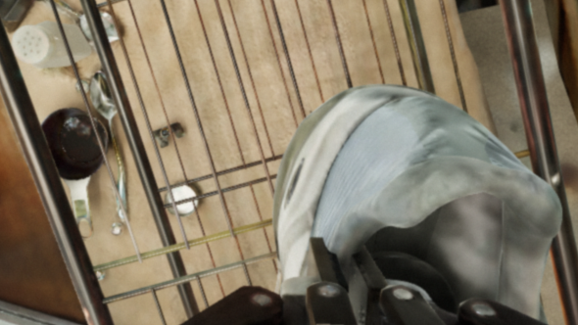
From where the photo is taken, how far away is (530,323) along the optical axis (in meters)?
0.117

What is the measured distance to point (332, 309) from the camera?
114 millimetres

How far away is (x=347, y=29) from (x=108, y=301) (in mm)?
416

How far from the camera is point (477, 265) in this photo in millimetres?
192

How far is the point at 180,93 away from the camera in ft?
1.816

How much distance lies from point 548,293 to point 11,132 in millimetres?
1586

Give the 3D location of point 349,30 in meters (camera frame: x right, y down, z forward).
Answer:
(0.073, -0.166, 0.550)

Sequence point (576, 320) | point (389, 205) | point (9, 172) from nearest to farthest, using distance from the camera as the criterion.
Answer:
1. point (389, 205)
2. point (576, 320)
3. point (9, 172)

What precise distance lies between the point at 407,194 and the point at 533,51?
0.571 ft

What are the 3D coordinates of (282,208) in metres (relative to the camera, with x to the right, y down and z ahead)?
(-0.004, 0.021, 0.213)

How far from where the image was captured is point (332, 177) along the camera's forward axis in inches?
7.29

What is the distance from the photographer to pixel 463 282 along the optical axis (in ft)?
0.640

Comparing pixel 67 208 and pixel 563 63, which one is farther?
pixel 563 63

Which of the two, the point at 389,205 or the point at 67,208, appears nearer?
the point at 389,205

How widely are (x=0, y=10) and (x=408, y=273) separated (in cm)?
53.1

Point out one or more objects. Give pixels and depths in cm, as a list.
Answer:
- dark wire rack (67, 236): 25.9 cm

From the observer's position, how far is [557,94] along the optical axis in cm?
138.0

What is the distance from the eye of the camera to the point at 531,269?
0.500ft
